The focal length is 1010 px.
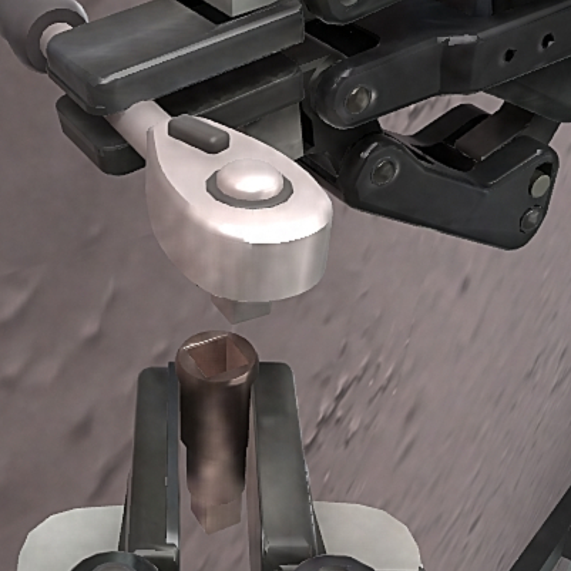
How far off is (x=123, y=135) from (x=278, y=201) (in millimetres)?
39

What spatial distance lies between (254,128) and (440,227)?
51 millimetres

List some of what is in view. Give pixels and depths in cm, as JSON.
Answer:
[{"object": "small ratchet", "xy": [262, 227], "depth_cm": 11.9}, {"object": "short extension bar", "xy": [207, 393], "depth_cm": 13.9}]

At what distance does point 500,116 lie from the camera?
21.8 cm

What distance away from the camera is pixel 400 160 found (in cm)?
18.5

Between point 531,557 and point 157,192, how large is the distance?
156.1 centimetres

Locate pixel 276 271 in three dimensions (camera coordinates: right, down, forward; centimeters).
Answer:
(-0.1, -0.2, 12.1)

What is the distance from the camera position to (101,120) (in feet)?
0.518

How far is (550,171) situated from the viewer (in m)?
0.214

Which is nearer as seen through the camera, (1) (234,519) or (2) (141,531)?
(2) (141,531)

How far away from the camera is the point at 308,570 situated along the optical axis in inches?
4.39

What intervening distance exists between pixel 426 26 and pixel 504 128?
1.78 inches

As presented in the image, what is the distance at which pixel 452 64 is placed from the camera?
0.177 m

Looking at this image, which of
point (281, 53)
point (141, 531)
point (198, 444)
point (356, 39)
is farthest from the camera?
point (356, 39)

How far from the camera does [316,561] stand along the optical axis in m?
0.113

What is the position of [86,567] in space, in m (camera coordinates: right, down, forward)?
(-0.022, 0.031, 0.109)

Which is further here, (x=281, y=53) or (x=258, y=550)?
(x=281, y=53)

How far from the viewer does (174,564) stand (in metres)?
0.116
